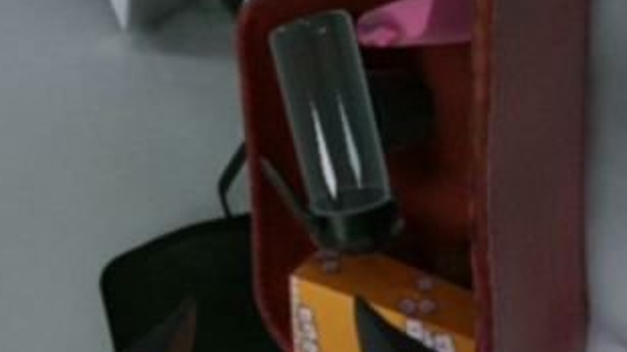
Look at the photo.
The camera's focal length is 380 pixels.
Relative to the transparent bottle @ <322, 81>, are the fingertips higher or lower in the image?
lower

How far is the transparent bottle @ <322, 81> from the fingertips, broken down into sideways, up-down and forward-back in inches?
1.7 in right / 5.0 in up / 5.0 in forward

